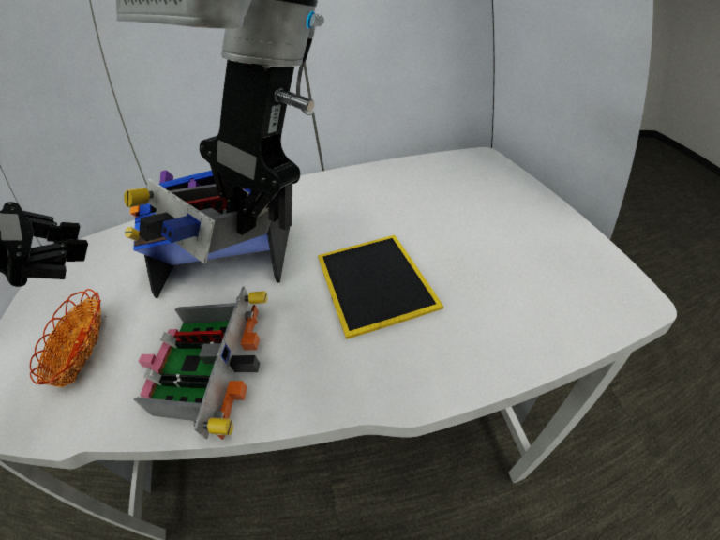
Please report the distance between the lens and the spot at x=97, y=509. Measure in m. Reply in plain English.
It's roughly 0.523m from the lens.
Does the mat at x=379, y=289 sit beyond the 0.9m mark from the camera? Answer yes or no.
No
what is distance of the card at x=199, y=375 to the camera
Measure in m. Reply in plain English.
It's 0.323m away.
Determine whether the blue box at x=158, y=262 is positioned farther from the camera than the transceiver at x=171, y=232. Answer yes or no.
Yes
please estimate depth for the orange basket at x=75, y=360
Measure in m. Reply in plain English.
0.335m from the camera.
